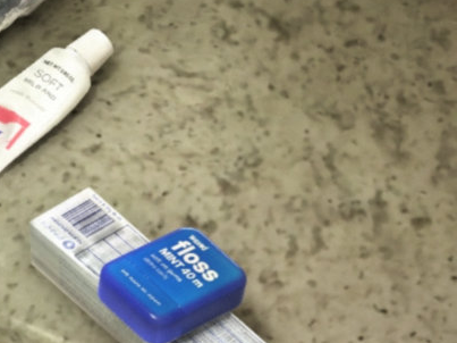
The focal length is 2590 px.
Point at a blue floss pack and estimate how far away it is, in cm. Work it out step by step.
Position in the image: (159, 295)
Edge pixels: (114, 314), (228, 257)
Size in pixels = √((228 − 114)² + (314 − 257)²) = 127 px
Actual size ≈ 5.4 cm
Depth = focal length × actual size / size in pixels = 2590 × 5.4 / 127 = 110.1 cm
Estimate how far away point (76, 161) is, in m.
1.17
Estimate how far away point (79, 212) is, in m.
1.11
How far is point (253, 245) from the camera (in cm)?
113.7
